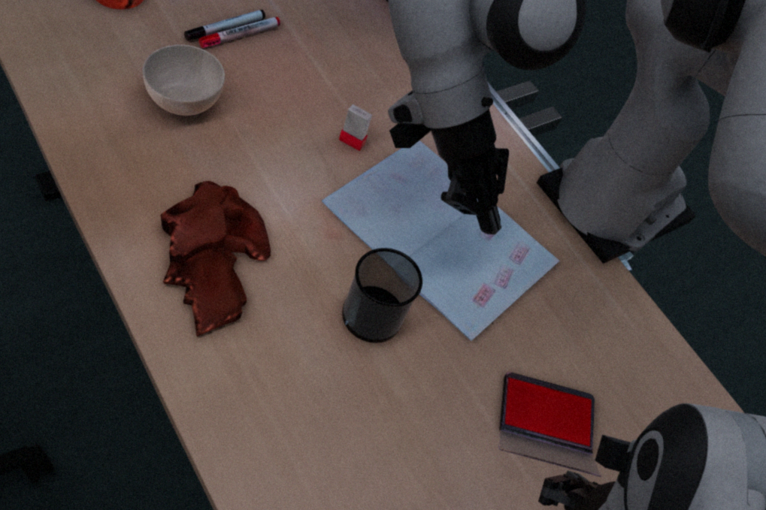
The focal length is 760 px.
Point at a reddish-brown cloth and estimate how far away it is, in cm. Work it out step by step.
Position in the image: (215, 293)
Opposite edges: (181, 200), (245, 303)
Apparent size = sqrt((245 - 181)**2 + (303 - 200)**2) = 121 px
True size ~ 16.7 cm
Distance = focal length * true size / apparent size = 760 * 16.7 / 121 = 104.9 cm
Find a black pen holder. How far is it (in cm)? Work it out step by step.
Position in the image: (400, 285)
Opposite edges: (358, 337), (401, 252)
Apparent size = sqrt((401 - 358)**2 + (337 - 252)**2) = 95 px
True size ~ 12.7 cm
Distance = focal length * true size / apparent size = 760 * 12.7 / 95 = 101.6 cm
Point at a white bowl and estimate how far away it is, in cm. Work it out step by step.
Position in the image: (195, 89)
Opposite edges: (142, 74), (223, 85)
Apparent size = sqrt((223 - 142)**2 + (85 - 74)**2) = 82 px
True size ~ 11.8 cm
Distance = focal length * true size / apparent size = 760 * 11.8 / 82 = 109.4 cm
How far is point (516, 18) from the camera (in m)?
0.769
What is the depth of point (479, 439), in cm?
96.1
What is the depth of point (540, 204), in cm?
119.4
